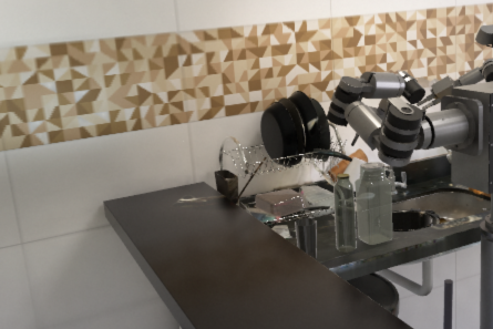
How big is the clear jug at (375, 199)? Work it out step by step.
Physical size ≈ 26.5 cm
Edges: (375, 169), (375, 244)
Apparent size = 244 − 169 = 75 px
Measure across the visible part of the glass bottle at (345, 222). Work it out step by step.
Physical size ≈ 27.1 cm
Edges: (342, 173), (347, 252)
Apparent size = √((347 − 342)² + (252 − 173)²) = 79 px
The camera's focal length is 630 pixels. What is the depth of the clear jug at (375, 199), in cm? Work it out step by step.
Depth = focal length × physical size / apparent size = 630 × 26.5 / 75 = 222.6 cm
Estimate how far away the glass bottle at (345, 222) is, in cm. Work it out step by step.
Depth = focal length × physical size / apparent size = 630 × 27.1 / 79 = 216.1 cm
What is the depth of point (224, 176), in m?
2.311
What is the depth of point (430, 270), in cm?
256.1
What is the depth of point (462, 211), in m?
2.736
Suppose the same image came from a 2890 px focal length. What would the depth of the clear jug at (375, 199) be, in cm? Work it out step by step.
Depth = focal length × physical size / apparent size = 2890 × 26.5 / 75 = 1021.1 cm
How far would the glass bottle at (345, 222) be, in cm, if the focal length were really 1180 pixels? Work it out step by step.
Depth = focal length × physical size / apparent size = 1180 × 27.1 / 79 = 404.8 cm
